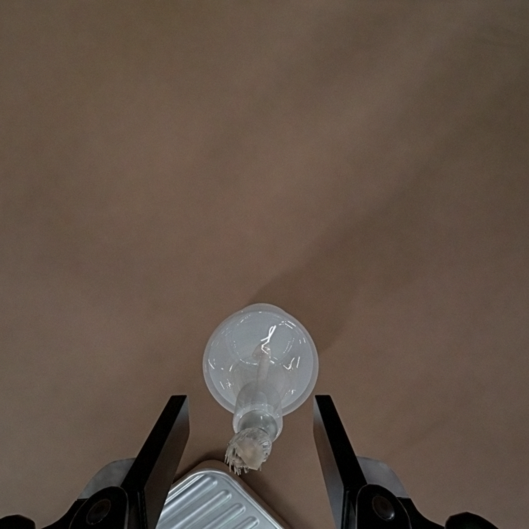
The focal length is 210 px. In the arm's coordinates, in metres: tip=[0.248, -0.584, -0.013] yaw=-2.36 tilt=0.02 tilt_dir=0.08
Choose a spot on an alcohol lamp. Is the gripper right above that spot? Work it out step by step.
Alcohol lamp: pixel (261, 355)
Where the gripper would land: (258, 332)
Error right in the image ≈ 0.004 m
Error up in the image ≈ 0.011 m (measured in the arm's xy plane; from this camera angle, the point appears below the landing spot)
Image right, in the arm's axes = (cos(yaw), sin(yaw)) = (cos(-2.36), sin(-2.36)) = (-0.710, -0.704)
Image up, in the arm's axes = (-sin(yaw), cos(yaw)) = (0.704, -0.710)
Move = error right × image right + error up × image up = 0.004 × (-0.710, -0.704) + 0.011 × (0.704, -0.710) = (0.005, -0.011) m
Target = tip + move = (0.248, -0.584) + (0.005, -0.011) = (0.253, -0.595) m
Distance to move = √(0.005² + (-0.011)²) = 0.012 m
Lined up (within 0.02 m)? 0.012 < 0.02, so yes
